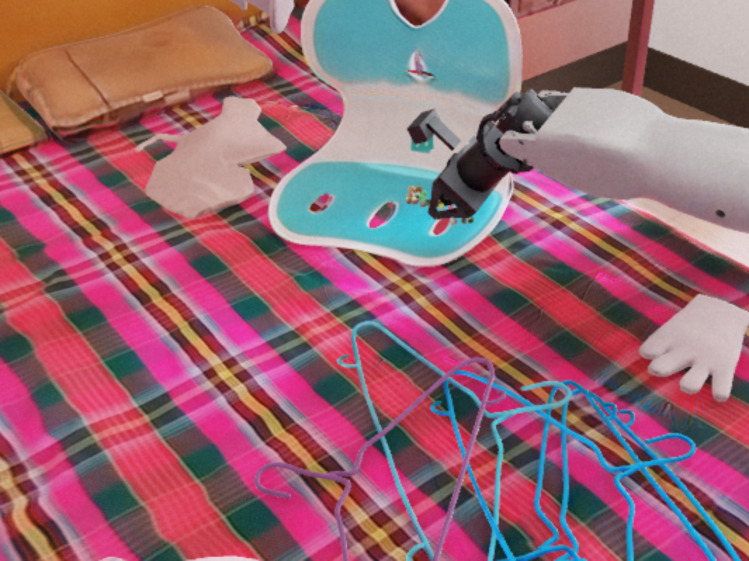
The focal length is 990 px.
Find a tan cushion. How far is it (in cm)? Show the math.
Pixel: (162, 52)
Endpoints: (33, 106), (238, 33)
Apparent size = √((238 - 33)² + (106 - 33)²) = 218 px
Physical size ≈ 41.9 cm
Depth = focal length × physical size / apparent size = 990 × 41.9 / 218 = 190.3 cm
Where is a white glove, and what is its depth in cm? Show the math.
Pixel: (718, 324)
Endpoints: (655, 331), (738, 357)
Apparent size = √((738 - 655)² + (357 - 331)²) = 87 px
Physical size ≈ 10.4 cm
Depth = focal length × physical size / apparent size = 990 × 10.4 / 87 = 118.3 cm
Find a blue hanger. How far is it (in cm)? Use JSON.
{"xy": [545, 544], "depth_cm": 99.2}
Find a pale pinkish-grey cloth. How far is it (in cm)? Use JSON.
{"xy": [198, 177], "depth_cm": 156.2}
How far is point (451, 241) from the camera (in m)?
1.422
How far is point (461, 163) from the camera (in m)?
1.272
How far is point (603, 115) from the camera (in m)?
1.106
